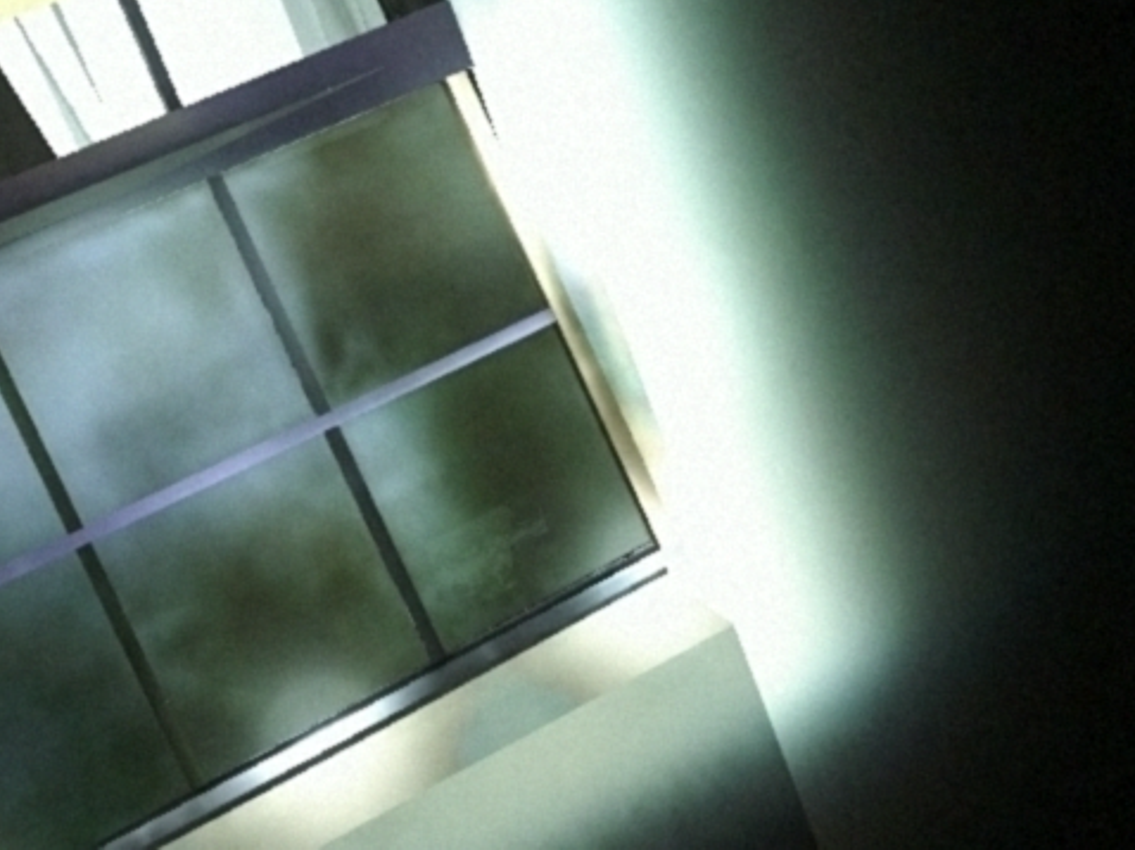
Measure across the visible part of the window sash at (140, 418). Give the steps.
Physical size: about 84.7 cm
Edge pixels: (42, 206), (300, 763)
Size in the image = sqrt((300 - 42)^2 + (763 - 206)^2) = 614 px
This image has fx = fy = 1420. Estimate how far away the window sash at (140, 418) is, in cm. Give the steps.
Depth = focal length * physical size / size in the image = 1420 * 84.7 / 614 = 195.9 cm
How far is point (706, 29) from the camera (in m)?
2.133
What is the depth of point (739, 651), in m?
2.237
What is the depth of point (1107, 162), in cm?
237.3
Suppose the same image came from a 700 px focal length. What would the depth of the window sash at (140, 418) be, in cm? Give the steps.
Depth = focal length * physical size / size in the image = 700 * 84.7 / 614 = 96.6 cm
